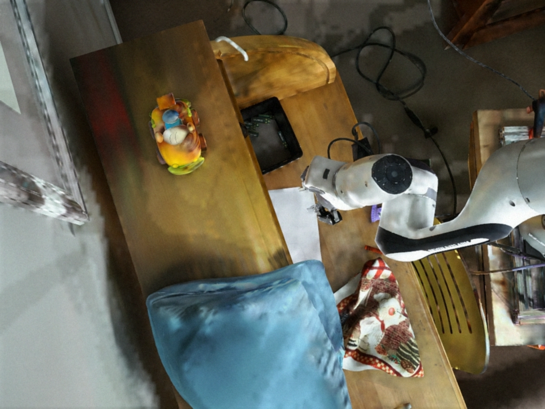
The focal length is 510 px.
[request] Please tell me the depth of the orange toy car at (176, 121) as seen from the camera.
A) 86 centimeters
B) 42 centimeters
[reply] A)
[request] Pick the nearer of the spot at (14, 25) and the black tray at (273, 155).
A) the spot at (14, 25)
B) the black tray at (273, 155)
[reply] A)
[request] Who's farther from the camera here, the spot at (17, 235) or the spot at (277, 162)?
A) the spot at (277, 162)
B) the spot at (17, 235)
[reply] A)
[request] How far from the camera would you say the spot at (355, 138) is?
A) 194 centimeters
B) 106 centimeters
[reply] B)
